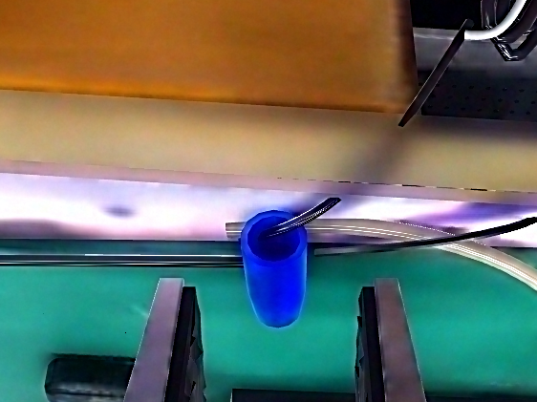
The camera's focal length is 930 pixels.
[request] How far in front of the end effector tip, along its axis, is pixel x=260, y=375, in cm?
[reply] About 3.9 centimetres
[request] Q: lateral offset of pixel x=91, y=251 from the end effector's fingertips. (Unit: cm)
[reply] Left 3.5 centimetres
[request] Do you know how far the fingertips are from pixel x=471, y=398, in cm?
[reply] About 8.7 centimetres
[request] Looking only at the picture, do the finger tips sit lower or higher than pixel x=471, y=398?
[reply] Higher
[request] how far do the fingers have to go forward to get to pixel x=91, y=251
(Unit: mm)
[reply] About 15 millimetres
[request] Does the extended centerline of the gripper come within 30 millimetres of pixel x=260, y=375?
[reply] Nope
